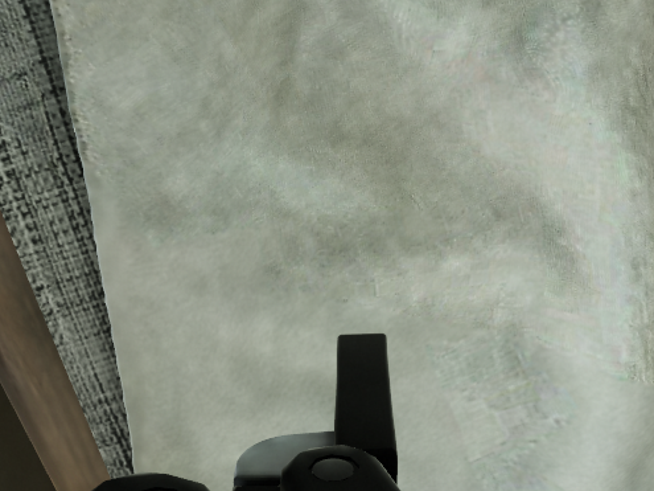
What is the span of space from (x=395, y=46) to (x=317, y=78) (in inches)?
0.95

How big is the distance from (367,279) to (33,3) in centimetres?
12.2

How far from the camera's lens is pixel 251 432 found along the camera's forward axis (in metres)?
0.351

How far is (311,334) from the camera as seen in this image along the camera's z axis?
1.129 ft

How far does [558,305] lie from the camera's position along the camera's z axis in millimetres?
337

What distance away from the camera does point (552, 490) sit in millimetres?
357

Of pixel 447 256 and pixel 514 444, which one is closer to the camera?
pixel 447 256

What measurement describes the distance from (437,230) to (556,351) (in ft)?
0.180

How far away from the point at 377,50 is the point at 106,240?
9.3 centimetres

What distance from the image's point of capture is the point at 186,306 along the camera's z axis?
1.089 feet

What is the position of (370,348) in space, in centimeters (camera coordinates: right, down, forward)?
(0.6, 1.4, 15.8)

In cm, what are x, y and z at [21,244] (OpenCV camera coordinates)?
(-8.9, 0.0, 33.6)

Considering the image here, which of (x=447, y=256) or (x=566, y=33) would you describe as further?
(x=447, y=256)

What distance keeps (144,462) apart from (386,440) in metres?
0.227

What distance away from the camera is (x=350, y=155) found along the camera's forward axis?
0.327m

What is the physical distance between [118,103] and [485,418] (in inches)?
5.87

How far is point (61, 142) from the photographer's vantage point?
32.8 centimetres

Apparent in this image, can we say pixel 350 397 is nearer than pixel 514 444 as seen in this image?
Yes

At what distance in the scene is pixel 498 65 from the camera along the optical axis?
317mm

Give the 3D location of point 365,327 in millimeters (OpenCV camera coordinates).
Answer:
(12, 25, 343)

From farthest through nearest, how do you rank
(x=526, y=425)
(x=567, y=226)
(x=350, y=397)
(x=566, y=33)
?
(x=526, y=425), (x=567, y=226), (x=566, y=33), (x=350, y=397)

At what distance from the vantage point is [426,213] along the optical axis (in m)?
0.332

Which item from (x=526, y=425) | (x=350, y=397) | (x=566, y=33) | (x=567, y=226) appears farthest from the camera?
(x=526, y=425)
